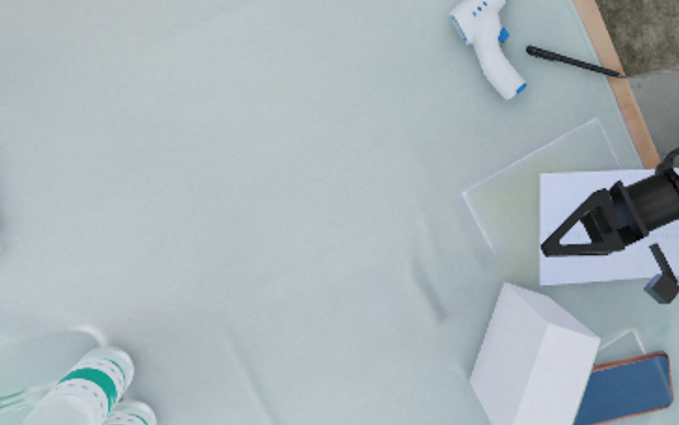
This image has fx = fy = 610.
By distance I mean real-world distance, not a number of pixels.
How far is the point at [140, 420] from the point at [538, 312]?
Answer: The point at [538, 312] lies at a distance from the point at [140, 420] of about 47.0 centimeters.
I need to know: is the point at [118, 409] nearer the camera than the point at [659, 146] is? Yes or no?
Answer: Yes.
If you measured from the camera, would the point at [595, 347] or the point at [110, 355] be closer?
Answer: Weighing the point at [595, 347] against the point at [110, 355] for camera distance, the nearer is the point at [595, 347].
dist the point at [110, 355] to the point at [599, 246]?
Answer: The straight-line distance between the point at [110, 355] and the point at [599, 246] is 57.0 centimeters.
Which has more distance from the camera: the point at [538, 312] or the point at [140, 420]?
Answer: Of the two, the point at [140, 420] and the point at [538, 312], the farther is the point at [140, 420].
